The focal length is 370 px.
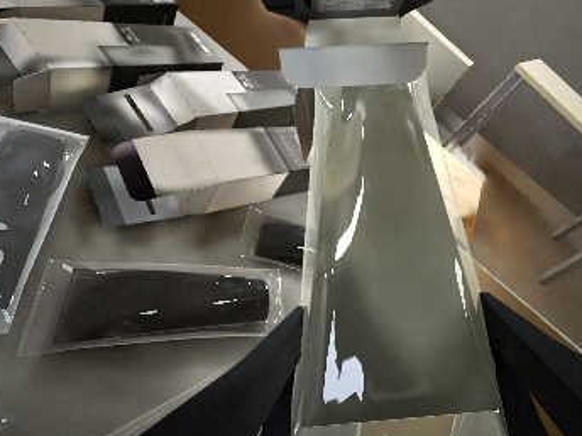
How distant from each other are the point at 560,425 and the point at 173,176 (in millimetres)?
322

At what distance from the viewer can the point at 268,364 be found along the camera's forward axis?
3.23 inches

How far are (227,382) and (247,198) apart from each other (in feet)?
1.068

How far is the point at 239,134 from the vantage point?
38.9cm

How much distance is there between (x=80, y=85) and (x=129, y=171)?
109 millimetres

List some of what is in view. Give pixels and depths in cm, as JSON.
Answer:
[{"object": "bagged tube", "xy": [437, 404], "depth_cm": 8.7}, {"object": "open box", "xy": [251, 161], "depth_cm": 37.4}]

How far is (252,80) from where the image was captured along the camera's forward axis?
0.449 m

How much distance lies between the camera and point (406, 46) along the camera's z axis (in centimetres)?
13.6

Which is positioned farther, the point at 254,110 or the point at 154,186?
the point at 254,110

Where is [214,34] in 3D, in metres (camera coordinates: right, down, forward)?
(-0.283, -0.723, 1.455)

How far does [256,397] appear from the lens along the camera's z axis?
2.97 inches

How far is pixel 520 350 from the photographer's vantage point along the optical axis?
71 mm

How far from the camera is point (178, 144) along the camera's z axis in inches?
14.00

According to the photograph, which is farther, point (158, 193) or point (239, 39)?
point (239, 39)

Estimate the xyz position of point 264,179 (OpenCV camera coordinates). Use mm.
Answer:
(-21, -41, 379)

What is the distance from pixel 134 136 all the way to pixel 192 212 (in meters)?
0.086

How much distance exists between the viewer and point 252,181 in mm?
371

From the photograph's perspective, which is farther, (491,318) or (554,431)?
(554,431)
